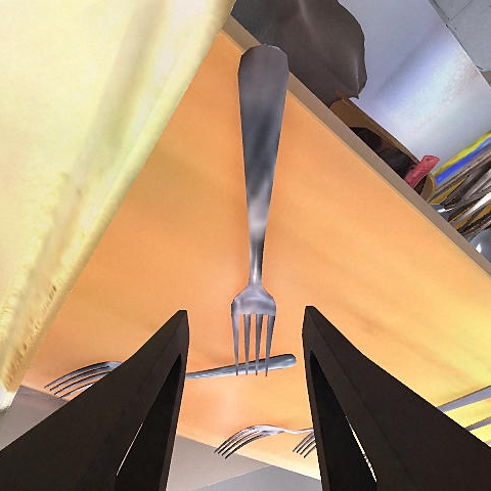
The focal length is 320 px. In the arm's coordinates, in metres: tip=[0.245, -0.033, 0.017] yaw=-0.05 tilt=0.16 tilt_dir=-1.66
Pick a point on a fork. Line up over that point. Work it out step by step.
Fork: pixel (262, 120)
Where the gripper would land: (247, 236)
Error right in the picture ≈ 0.004 m
Error up in the picture ≈ 0.056 m
Picture right, in the arm's axes = (cos(yaw), sin(yaw)) = (cos(-0.05), sin(-0.05)) = (0.999, -0.050)
Picture up, in the arm's axes = (-sin(yaw), cos(yaw)) = (0.050, 0.999)
Move = error right × picture right + error up × picture up = 0.004 × (0.999, -0.050) + 0.056 × (0.050, 0.999) = (0.007, 0.056) m
Goal = tip + move = (0.245, -0.033) + (0.007, 0.056) = (0.252, 0.023) m
Length of the move = √(0.007² + 0.056²) = 0.056 m
Lined up before the move (within 0.02 m)? 0.056 ≥ 0.02, so no
